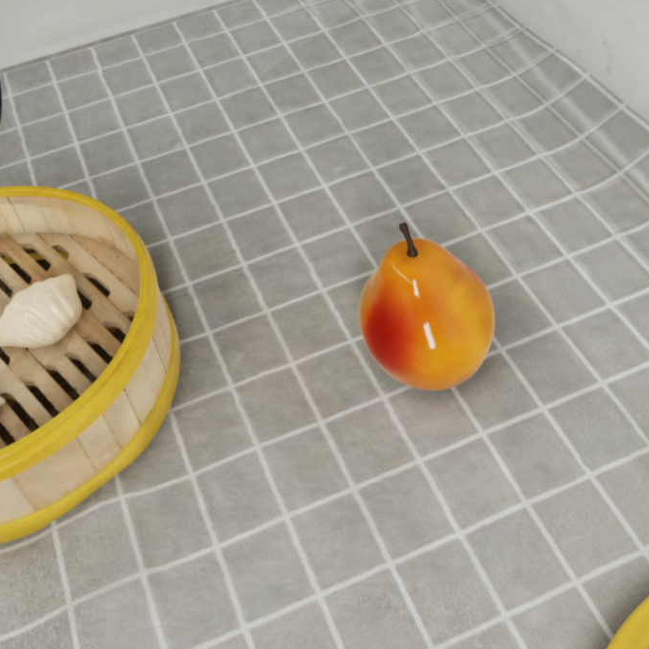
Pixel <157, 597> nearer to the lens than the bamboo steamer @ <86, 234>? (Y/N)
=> Y
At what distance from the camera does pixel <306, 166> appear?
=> ~0.678m
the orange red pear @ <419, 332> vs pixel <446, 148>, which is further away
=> Pixel <446, 148>
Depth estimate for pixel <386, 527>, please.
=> ~0.480m
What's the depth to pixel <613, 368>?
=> ~0.526m
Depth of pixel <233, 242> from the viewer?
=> ~0.633m
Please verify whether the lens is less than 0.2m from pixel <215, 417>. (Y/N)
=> N
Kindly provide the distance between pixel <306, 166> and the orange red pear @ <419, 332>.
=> ~0.233m
